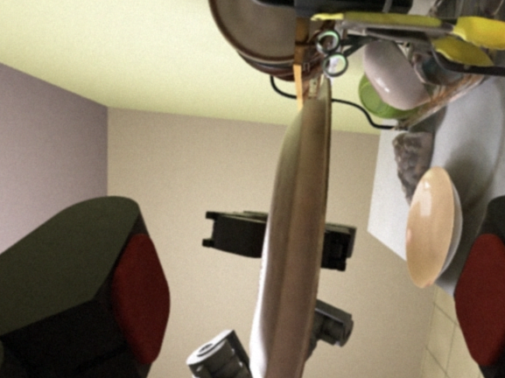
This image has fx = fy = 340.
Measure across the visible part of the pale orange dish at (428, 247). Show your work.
Real size ≈ 23.2 cm
Opposite edges: (425, 286), (442, 168)
Apparent size = √((442 − 425)² + (286 − 168)²) = 119 px
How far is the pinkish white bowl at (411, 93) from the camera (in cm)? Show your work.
Real size ≈ 8.3 cm
Opposite edges: (373, 88), (410, 64)
Apparent size = √((410 − 373)² + (88 − 64)²) = 44 px
Distance from the camera = focal length × real size ÷ apparent size = 340 × 8.3 ÷ 44 = 64.1 cm
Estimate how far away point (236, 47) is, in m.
0.547
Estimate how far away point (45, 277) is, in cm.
7.9
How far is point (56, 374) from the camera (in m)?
0.078
